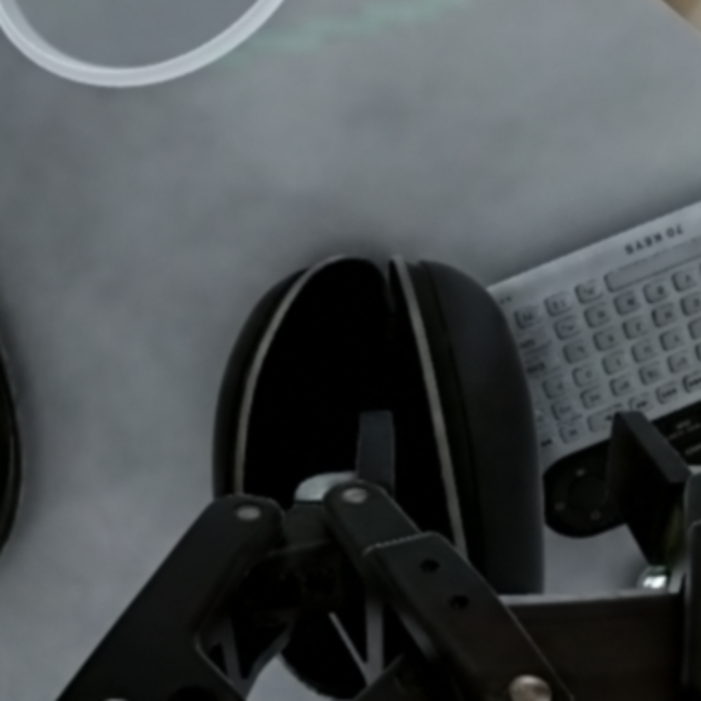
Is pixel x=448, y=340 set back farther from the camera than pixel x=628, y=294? no
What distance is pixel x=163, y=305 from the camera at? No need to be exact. approx. 24cm
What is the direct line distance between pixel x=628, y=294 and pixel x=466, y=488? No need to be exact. approx. 8cm
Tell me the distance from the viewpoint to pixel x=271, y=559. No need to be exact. approx. 11cm
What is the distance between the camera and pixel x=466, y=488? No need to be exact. approx. 17cm
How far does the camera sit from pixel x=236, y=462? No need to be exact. approx. 18cm
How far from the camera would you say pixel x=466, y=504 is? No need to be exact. approx. 17cm
